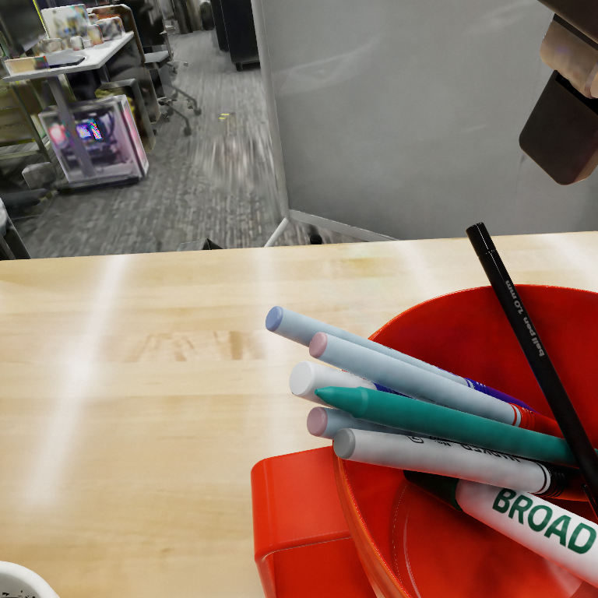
Can you tell if the black ball pen at (486, 250) is closer to the camera than the green felt pen at (457, 423)? No
Pixel (536, 566) closer than pixel (310, 423)? No
Given pixel (428, 149) and pixel (307, 496), return the one farther from the camera. pixel (428, 149)
Compute the depth of pixel (414, 469) in camera coordinates. In mm, please. Leave out the unit. 128
